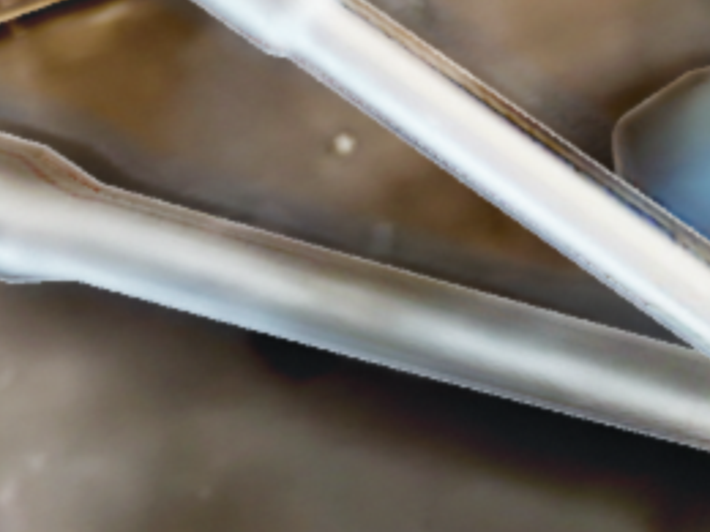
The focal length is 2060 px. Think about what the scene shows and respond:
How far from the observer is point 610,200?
0.329 m

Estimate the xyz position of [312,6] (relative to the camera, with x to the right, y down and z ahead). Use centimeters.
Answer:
(-0.7, -4.2, 33.9)

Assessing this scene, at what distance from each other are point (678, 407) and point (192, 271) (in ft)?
0.286

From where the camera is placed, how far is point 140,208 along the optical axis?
348 millimetres

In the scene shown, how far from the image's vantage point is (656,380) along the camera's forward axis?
1.173 feet

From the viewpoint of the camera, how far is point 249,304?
0.349 metres

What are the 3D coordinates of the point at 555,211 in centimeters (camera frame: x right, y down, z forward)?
(3.2, -0.9, 33.0)

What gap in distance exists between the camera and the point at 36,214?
13.40 inches

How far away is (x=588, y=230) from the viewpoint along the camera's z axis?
1.077 feet

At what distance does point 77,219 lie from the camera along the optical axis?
0.343 m

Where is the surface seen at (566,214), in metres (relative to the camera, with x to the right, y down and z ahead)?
(0.033, -0.008, 0.329)

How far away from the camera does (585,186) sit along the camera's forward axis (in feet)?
1.081

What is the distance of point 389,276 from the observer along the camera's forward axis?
0.354 meters
